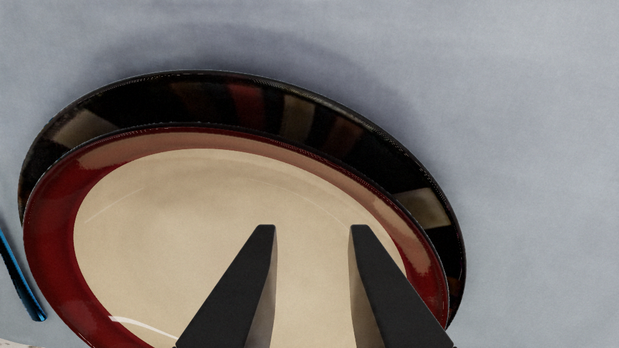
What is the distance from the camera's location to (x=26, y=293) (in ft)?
0.874

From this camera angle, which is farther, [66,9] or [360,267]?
[66,9]

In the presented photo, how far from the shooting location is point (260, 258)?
78mm

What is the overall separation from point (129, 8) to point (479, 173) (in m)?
0.168

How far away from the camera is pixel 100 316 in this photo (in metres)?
0.224

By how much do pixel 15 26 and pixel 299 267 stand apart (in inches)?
6.61

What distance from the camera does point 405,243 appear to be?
16.4 centimetres

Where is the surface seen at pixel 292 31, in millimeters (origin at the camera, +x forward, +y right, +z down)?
(155, -7, -57)

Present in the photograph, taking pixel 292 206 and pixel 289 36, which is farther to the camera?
pixel 292 206

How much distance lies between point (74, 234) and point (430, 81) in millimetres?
182

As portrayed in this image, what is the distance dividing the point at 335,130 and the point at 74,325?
186 millimetres

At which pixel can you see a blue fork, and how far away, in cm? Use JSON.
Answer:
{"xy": [33, 310], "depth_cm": 27.9}

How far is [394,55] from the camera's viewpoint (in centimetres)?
15.6

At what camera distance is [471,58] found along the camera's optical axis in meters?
0.154

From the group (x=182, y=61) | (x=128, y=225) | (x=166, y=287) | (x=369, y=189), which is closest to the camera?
(x=369, y=189)

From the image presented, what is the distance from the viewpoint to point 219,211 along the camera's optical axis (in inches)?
7.34

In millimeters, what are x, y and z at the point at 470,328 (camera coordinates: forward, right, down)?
(250, 103, 100)

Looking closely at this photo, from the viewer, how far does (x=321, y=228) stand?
18.5cm
